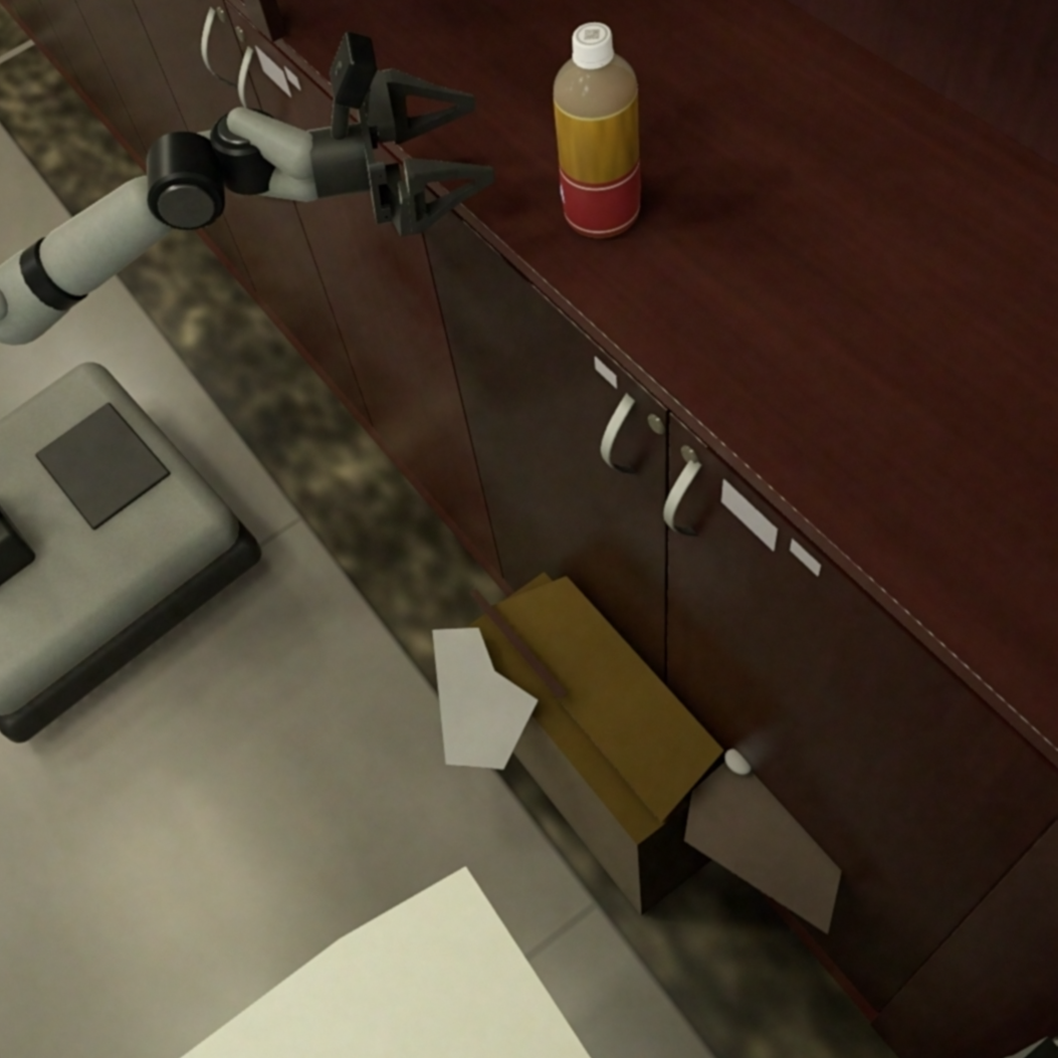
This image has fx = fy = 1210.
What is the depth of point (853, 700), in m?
0.980
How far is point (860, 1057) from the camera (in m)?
1.512
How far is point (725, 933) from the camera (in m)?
1.614
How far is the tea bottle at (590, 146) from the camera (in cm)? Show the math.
True size ≈ 6.4 cm
Opposite edges: (558, 149), (638, 143)
Size in the image = sqrt((638 - 558)^2 + (149 - 143)^2) = 80 px
Distance from the camera = focal length * true size / size in the image = 1210 * 6.4 / 80 = 96.8 cm
